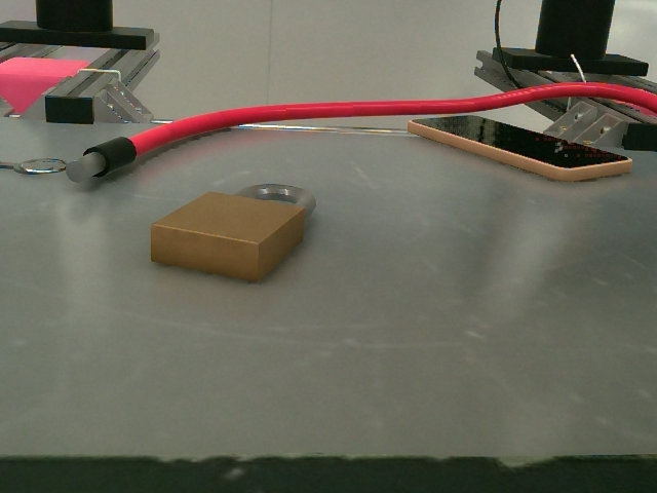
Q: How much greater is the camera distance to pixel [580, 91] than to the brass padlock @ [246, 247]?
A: Approximately 35.5 cm.
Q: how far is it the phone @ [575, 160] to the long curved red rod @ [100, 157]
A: Approximately 28.3 cm.
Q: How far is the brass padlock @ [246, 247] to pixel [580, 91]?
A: Approximately 44.4 cm.
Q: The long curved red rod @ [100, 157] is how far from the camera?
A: Approximately 40.7 cm.
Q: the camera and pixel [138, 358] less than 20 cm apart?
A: Nope.
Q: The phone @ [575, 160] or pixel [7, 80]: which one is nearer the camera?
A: The phone @ [575, 160].
